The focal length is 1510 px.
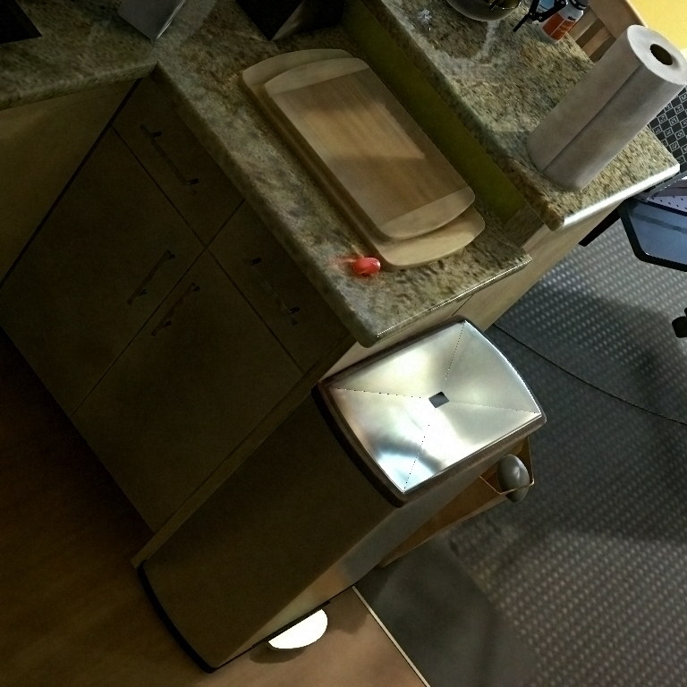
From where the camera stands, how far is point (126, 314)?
8.925ft

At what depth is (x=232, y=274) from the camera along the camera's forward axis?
2.54 meters

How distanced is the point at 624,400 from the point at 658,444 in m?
0.15

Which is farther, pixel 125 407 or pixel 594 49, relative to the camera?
pixel 594 49

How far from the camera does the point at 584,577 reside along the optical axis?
3.64 metres

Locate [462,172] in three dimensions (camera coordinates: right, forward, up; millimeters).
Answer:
(216, 2754, 313)

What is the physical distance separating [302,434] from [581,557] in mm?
1364

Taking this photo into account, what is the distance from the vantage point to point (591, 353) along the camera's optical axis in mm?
4212

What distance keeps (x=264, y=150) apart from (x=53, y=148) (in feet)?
1.22

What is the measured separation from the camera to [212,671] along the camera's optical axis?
2.86 metres

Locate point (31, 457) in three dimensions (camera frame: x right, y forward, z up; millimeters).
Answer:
(-606, 2934, -222)

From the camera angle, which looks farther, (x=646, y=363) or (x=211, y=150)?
(x=646, y=363)

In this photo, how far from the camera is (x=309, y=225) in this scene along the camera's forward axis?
241.1cm

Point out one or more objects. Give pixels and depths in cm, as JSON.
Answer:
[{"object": "light wooden cutting board", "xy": [388, 258], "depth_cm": 244.9}, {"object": "pedal bin", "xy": [267, 523], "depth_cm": 263.6}, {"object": "white paper towel roll", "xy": [564, 146], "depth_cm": 263.0}]

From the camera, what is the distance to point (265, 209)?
7.836ft

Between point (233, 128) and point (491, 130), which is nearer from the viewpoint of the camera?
point (233, 128)

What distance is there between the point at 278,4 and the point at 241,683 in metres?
1.28

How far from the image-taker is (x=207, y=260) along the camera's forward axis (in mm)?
2562
